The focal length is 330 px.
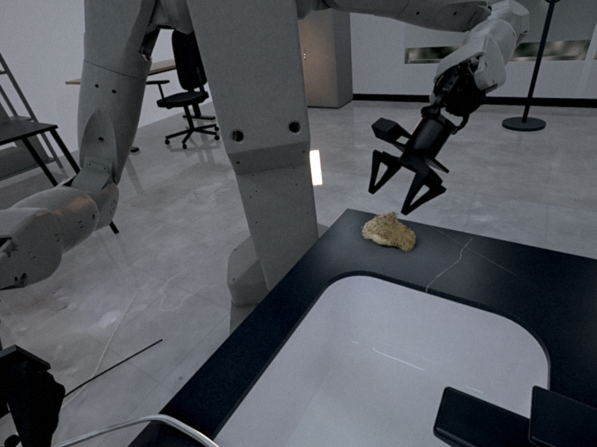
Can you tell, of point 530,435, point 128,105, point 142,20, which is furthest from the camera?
point 128,105

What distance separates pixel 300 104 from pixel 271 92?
0.062 meters

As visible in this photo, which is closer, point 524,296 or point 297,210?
point 524,296

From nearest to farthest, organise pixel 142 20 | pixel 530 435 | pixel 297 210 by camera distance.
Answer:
pixel 530 435 < pixel 142 20 < pixel 297 210

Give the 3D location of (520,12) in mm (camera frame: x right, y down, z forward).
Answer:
(503, -478, 733)

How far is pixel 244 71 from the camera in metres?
0.635

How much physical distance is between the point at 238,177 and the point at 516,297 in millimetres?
612

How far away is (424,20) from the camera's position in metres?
0.750

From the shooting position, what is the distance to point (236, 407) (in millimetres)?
406

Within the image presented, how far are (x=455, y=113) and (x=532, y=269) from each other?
0.283 meters

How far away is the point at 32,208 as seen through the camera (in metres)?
0.477

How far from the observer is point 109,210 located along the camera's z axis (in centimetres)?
75.3

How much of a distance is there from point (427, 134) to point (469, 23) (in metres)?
0.472

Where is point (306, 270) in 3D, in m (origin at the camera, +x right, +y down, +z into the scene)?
(0.015, 0.082, 0.585)

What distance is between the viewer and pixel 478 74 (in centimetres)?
50.9

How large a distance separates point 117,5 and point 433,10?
0.640 meters

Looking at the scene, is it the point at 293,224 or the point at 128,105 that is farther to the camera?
the point at 293,224

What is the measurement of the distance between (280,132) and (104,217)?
0.414 m

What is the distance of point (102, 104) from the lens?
0.683 metres

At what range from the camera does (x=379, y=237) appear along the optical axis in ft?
1.936

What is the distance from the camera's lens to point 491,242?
0.581 metres

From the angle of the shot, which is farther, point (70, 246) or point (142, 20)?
point (142, 20)

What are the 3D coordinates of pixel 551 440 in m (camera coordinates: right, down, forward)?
(0.139, 0.120, 0.177)
